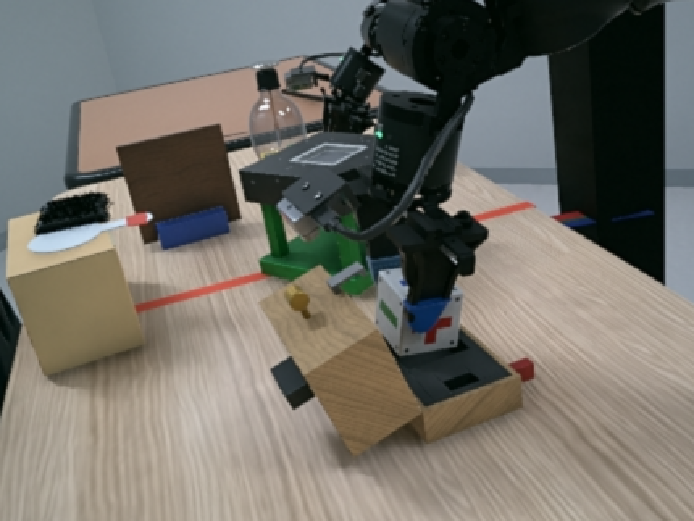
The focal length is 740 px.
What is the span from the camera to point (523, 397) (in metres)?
0.531

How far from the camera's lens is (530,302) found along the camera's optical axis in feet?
2.139

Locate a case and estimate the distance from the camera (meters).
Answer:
[473, 376], 0.517 meters

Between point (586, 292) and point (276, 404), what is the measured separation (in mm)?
292

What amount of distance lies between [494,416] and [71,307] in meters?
0.374

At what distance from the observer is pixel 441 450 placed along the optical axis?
49.3 centimetres

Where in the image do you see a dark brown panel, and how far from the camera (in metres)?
(167, 170), 0.882 metres

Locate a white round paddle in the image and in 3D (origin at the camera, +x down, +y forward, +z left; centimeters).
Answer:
(79, 237), at (-2.1, 67.6, 24.3)

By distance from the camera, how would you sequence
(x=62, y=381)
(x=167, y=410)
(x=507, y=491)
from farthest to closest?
(x=62, y=381) > (x=167, y=410) > (x=507, y=491)

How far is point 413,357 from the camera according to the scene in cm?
58.5

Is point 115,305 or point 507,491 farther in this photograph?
point 115,305

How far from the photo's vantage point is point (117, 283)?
0.654m

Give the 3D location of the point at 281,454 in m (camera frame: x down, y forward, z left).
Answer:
(0.135, 0.515, 0.046)

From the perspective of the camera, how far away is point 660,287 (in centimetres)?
64.1

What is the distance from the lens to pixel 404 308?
509mm

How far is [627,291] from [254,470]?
1.180 feet

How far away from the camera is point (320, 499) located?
46.9 cm

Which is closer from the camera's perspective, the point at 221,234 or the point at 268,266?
the point at 268,266

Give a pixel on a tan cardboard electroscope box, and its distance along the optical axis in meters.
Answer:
(89, 326), 0.658 meters

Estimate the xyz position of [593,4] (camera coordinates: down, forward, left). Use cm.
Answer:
(-15.0, 43.0, -14.4)

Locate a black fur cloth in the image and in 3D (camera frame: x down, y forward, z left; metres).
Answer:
(92, 212), at (-0.047, 0.712, 0.244)

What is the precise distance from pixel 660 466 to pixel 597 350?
13.4 centimetres
